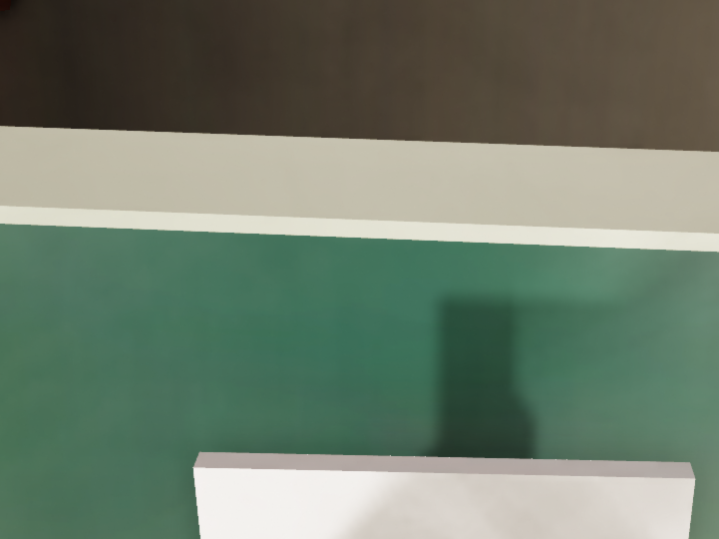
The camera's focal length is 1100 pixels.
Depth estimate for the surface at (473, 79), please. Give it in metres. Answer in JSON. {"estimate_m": 0.864}
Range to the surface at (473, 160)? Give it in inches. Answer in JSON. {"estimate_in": 5.6}
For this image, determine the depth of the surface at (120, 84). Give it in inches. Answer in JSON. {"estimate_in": 35.2}
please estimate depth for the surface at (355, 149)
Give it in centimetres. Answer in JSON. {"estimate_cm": 14.7}
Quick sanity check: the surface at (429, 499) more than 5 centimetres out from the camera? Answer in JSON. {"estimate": true}
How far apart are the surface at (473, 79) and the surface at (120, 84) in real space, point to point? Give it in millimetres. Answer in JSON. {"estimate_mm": 282}
